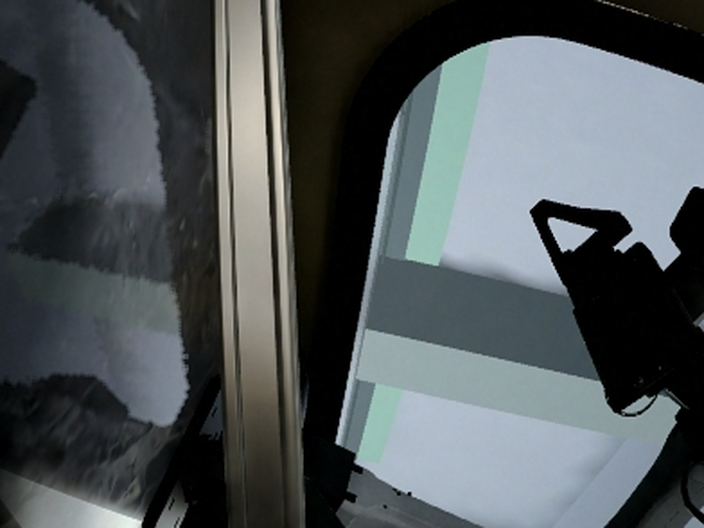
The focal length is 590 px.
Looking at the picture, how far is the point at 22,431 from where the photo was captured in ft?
0.812

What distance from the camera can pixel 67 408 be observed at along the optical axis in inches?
11.47

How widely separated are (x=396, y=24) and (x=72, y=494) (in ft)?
1.517

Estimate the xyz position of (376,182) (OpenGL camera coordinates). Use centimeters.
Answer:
(2.6, 8.5, -61.8)

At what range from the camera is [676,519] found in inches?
17.41

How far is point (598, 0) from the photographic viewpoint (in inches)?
17.99

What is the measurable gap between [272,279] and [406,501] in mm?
497

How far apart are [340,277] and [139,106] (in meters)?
0.421

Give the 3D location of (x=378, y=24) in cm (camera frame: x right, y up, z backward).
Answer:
(2.8, 22.0, -51.7)

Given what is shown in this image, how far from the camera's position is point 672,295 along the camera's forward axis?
0.342 m

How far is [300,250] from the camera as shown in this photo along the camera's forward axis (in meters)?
0.700

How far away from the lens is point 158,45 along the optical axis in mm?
321

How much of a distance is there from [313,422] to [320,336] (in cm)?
19.2

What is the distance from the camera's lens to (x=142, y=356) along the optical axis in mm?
390

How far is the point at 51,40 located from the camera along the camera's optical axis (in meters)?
0.218

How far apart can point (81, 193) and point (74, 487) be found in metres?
0.179

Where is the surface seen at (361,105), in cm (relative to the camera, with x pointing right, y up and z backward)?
(1.2, 15.5, -56.6)
